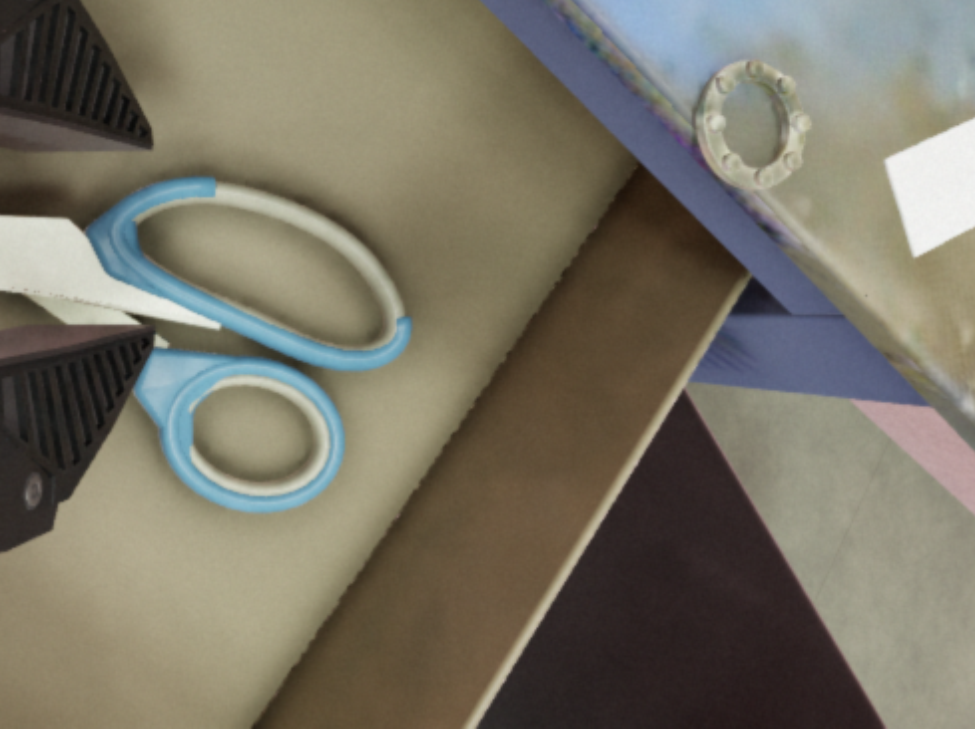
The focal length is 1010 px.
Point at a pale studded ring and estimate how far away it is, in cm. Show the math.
Position in the image: (712, 104)
Edges: (727, 65), (776, 184)
Apparent size = √((776 - 727)² + (184 - 65)²) = 129 px
Physical size ≈ 2.1 cm
Distance from the camera = focal length · physical size / apparent size = 1010 · 2.1 / 129 = 16.4 cm
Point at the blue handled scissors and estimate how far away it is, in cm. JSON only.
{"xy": [62, 261], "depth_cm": 23.7}
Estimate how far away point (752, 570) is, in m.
0.76
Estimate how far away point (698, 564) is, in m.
0.74
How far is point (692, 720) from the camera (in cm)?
73.0
